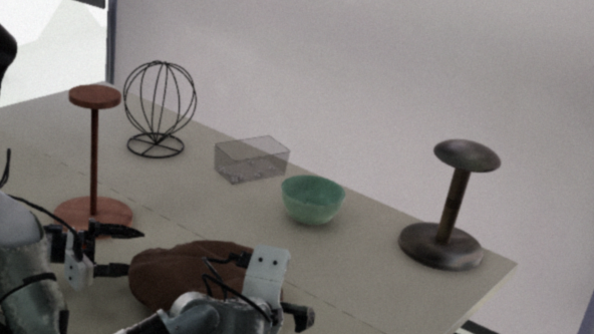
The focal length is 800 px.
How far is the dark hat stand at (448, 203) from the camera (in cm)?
151.5
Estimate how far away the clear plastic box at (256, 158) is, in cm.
175.6
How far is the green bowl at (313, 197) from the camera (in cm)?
157.4
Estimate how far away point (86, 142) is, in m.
1.803
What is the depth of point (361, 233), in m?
1.604
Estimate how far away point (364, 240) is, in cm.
158.1
